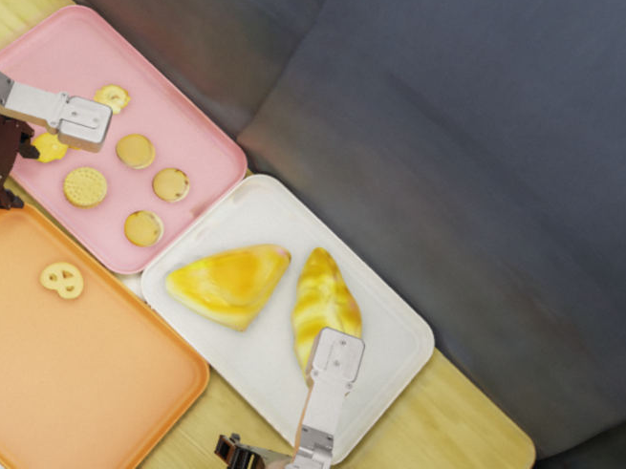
### What's the golden triangular pastry located at column 207, row 280's width? Report lengths in inches.
3.6 inches

### Determine whether the round cookie located at column 140, row 230 is narrower than 2.6 inches. Yes or no?
yes

### Estimate depth: the round cookie located at column 140, row 230. Report lengths in inches.
45.7 inches

### What gripper opening do I need for the yellow textured round cookie located at column 79, row 181? Report lengths in inches.
1.9 inches

